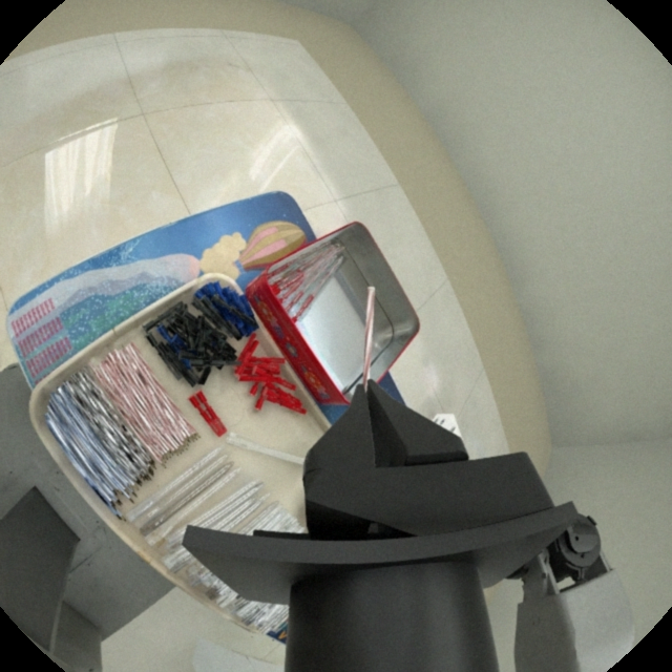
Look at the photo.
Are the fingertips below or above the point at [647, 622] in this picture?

Above

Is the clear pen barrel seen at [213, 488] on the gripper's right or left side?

Left

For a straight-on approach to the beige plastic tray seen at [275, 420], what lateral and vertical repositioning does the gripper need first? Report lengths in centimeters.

Left by 9 cm; down by 15 cm

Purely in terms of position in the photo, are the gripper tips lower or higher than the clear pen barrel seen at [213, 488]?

Higher

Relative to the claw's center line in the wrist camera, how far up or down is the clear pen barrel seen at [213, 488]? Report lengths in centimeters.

Down by 17 cm

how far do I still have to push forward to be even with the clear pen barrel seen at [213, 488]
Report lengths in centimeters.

Around 4 cm

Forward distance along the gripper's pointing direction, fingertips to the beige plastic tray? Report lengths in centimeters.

Around 13 cm

